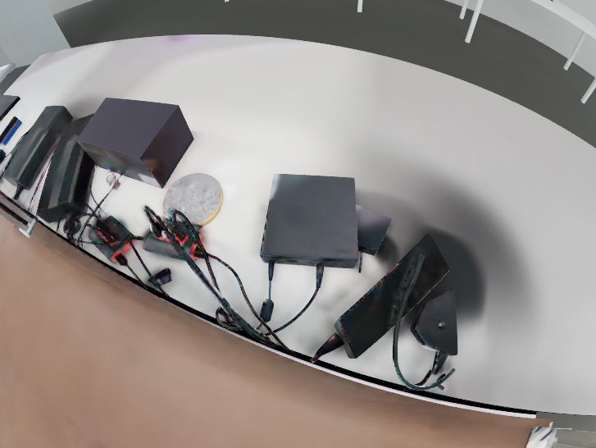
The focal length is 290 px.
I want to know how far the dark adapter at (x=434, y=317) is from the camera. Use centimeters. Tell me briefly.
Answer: Roughly 37.3cm.
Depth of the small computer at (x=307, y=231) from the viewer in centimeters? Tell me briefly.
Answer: Maybe 42.7cm.
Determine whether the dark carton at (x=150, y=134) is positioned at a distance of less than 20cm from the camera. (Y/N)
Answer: N.
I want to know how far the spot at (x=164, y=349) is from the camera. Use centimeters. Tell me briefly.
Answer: Its depth is about 39.0cm.
